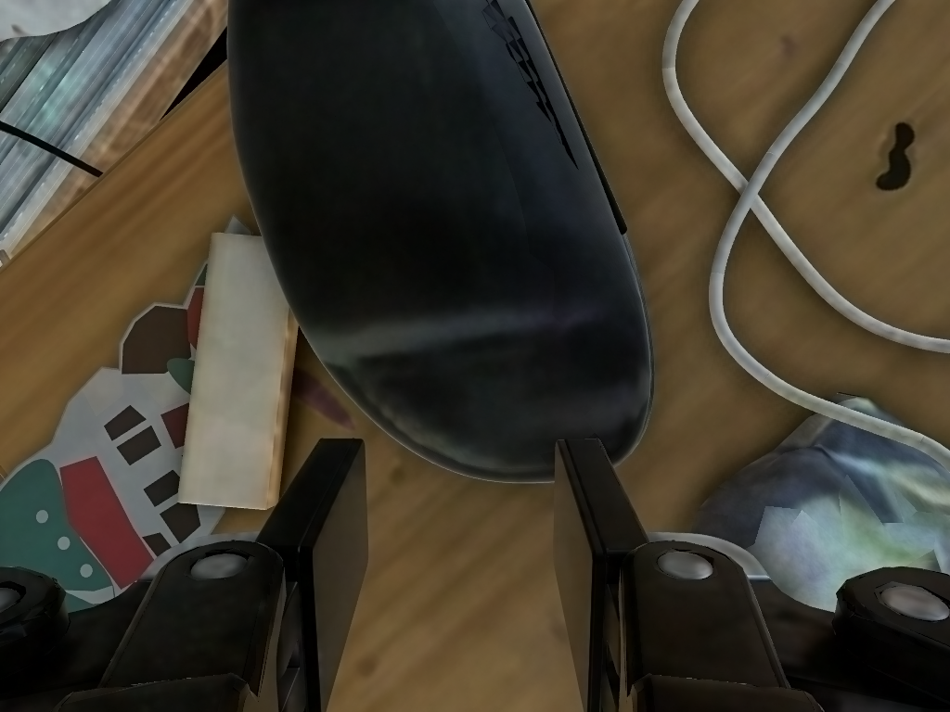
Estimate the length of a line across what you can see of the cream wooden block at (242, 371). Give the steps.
Actual size ≈ 7.5 cm
Edges: (227, 507), (258, 236)
Apparent size = √((258 − 227)² + (507 − 236)²) = 273 px
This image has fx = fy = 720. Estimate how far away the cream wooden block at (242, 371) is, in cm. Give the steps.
Distance from the camera = focal length × actual size / apparent size = 720 × 7.5 / 273 = 19.8 cm
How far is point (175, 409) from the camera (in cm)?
21.2
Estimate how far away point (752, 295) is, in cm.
20.2
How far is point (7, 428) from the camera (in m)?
0.219
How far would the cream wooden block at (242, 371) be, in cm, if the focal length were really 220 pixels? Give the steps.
Distance from the camera = focal length × actual size / apparent size = 220 × 7.5 / 273 = 6.0 cm
